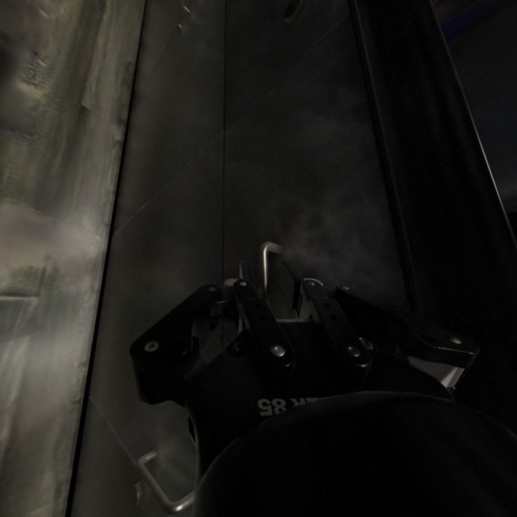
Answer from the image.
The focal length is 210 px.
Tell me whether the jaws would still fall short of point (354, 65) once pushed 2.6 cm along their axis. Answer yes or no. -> Yes
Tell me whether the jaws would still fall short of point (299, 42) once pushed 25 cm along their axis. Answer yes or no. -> No
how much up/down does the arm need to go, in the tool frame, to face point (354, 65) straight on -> Offset is 15.7 cm up.
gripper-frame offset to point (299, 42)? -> Go 4.8 cm right, 20.4 cm up and 13.1 cm forward.
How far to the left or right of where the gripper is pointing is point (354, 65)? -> Something like 7.5 cm right.
